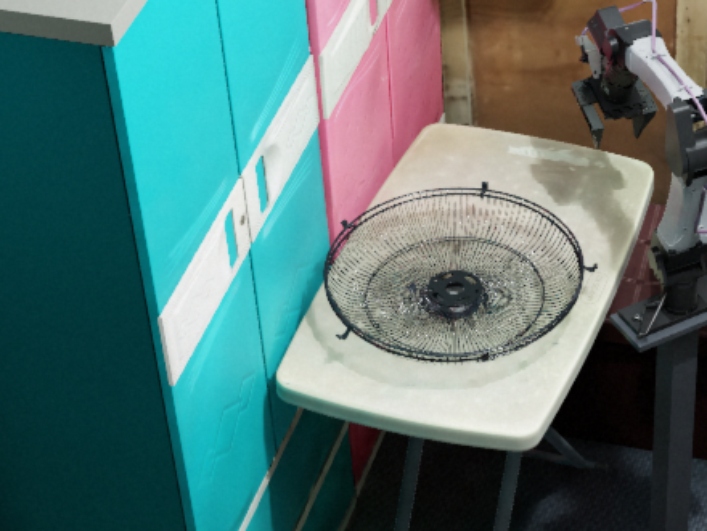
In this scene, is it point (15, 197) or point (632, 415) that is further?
point (632, 415)

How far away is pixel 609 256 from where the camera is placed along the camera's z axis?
3957 mm

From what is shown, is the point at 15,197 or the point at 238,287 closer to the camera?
the point at 15,197

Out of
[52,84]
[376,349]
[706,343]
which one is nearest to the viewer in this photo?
[52,84]

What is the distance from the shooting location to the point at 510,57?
4564 millimetres

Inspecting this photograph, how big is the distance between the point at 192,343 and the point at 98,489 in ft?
1.128

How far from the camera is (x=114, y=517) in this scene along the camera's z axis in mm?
3630

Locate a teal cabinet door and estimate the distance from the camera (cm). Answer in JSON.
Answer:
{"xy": [286, 237], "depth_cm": 379.6}

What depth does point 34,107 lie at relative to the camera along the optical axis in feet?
10.119

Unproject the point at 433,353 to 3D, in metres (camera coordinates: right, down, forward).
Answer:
(0.133, 0.146, 3.667)

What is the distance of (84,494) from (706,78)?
5.284 ft

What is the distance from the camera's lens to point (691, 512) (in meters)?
4.440

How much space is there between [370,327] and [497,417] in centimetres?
31.9

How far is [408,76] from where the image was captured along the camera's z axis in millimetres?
4354

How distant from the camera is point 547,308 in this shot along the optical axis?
3.820 m

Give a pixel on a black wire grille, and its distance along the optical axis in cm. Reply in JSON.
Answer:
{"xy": [450, 298], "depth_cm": 384.3}

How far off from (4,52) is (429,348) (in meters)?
1.071

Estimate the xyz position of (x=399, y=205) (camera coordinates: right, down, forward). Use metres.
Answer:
(0.083, -0.110, 4.000)

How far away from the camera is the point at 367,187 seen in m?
4.198
